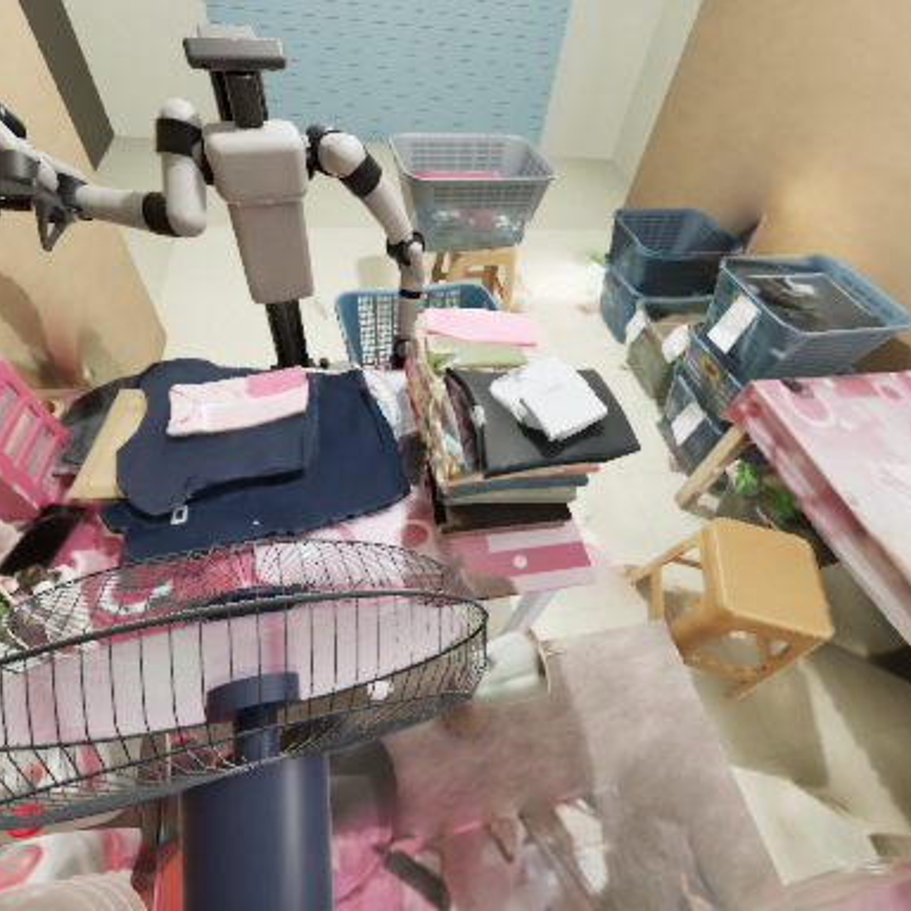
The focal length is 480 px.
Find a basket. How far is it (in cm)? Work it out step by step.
Position in the image: (485, 226)
Endpoints: (400, 193), (545, 193)
Size in the image = 545 − 400 = 145 px
Real size ≈ 57.0 cm
Distance = focal length × real size ÷ size in the image = 480 × 57.0 ÷ 145 = 188.7 cm
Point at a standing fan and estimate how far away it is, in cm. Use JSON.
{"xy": [283, 793], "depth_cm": 38.3}
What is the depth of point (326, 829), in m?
0.40
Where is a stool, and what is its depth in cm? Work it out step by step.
Position in the image: (755, 591)
Endpoints: (674, 643), (813, 551)
Size in the image = √((813 − 674)² + (643 − 551)²) = 167 px
Real size ≈ 44.2 cm
Distance = focal length × real size ÷ size in the image = 480 × 44.2 ÷ 167 = 127.0 cm
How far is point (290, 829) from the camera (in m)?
0.37
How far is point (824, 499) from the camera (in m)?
1.27
